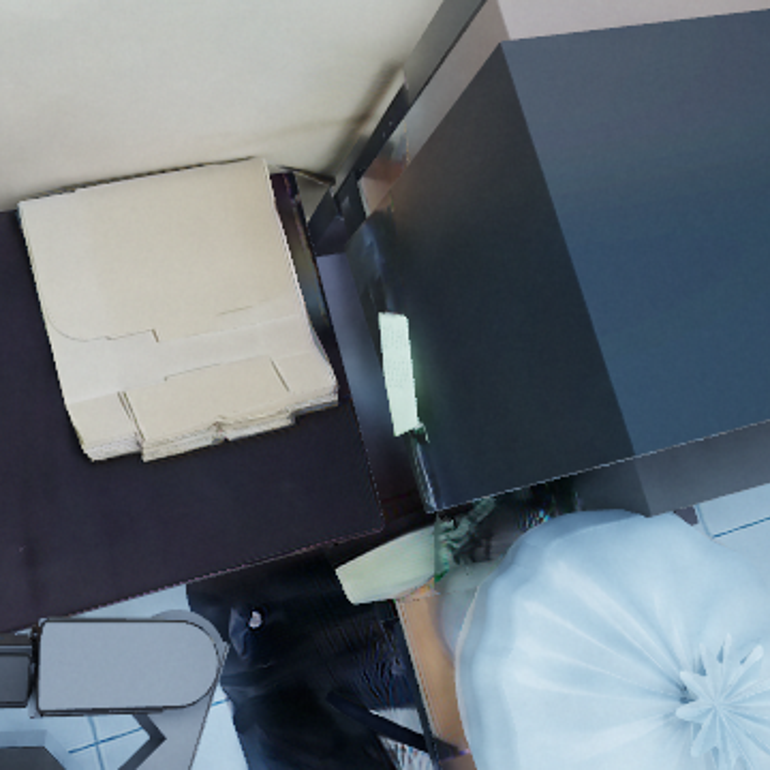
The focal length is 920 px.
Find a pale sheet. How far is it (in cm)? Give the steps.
Position in the image: (379, 557)
Opposite edges: (340, 583), (433, 543)
Size in the image = √((433 − 340)² + (583 − 543)²) = 101 px
Physical size ≈ 17.6 cm
Depth = focal length × physical size ÷ size in the image = 920 × 17.6 ÷ 101 = 160.3 cm
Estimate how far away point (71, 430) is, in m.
1.194
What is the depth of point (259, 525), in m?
1.226
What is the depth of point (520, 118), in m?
0.818
